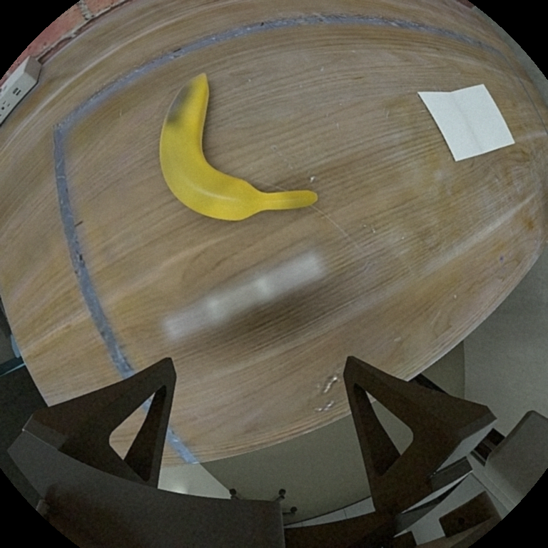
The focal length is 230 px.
### Please give distance of point column 141, row 99 from the folded white paper at column 469, row 125. Use inches. Tell me briefly.
I get 16.6 in.

### What's the distance to the folded white paper at column 469, row 125 from the camera position? Use inches. Tell me briefly.
7.6 in or so.

### From the viewpoint of this shot, is point column 322, row 31 under 20 in away? Yes or no?
Yes.

### What distance is point column 312, row 425 from the camera at? Use inches. Tell me briefly.
The depth is 8.3 in.

